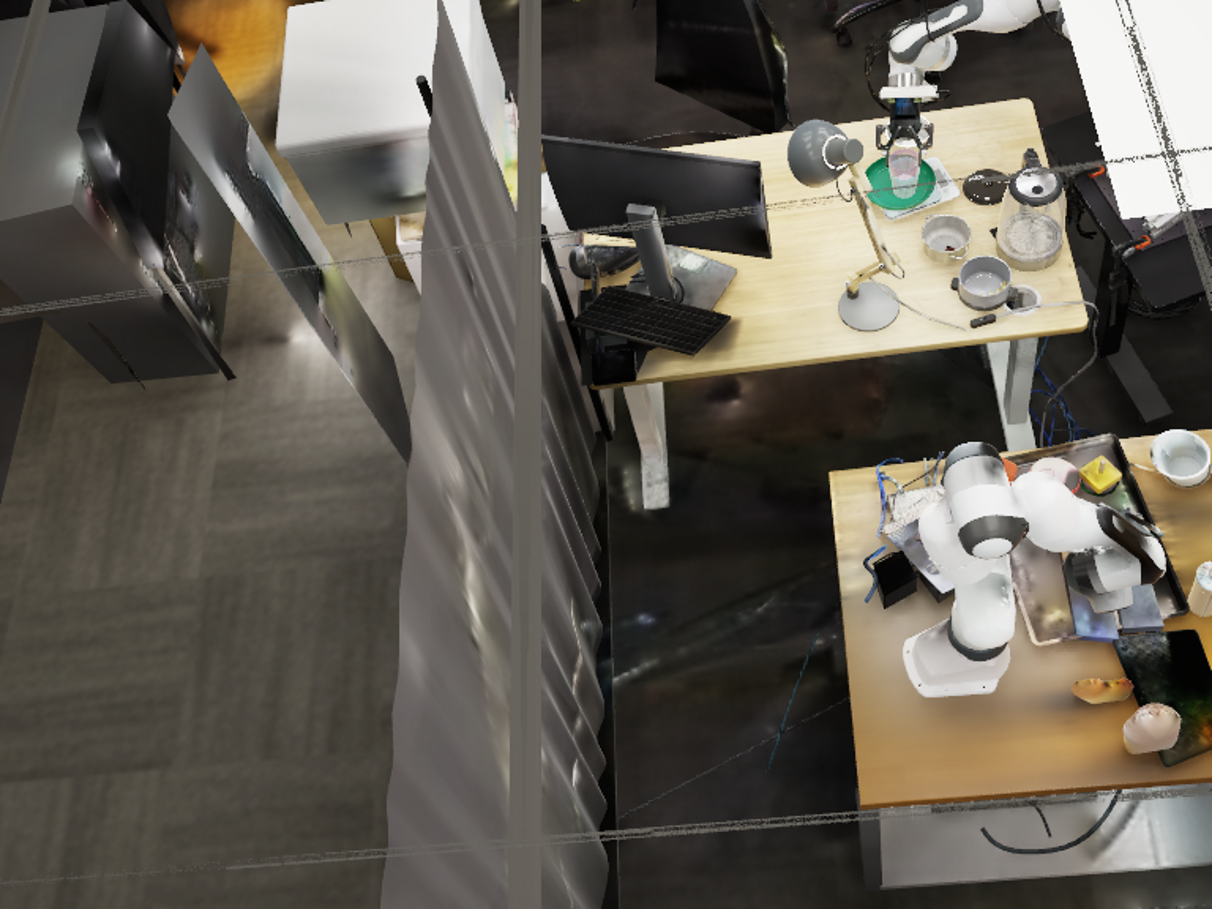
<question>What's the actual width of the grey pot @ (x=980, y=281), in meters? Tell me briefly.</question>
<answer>0.14 meters or so.</answer>
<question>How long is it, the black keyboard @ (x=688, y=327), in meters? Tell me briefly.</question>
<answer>Roughly 0.32 meters.</answer>
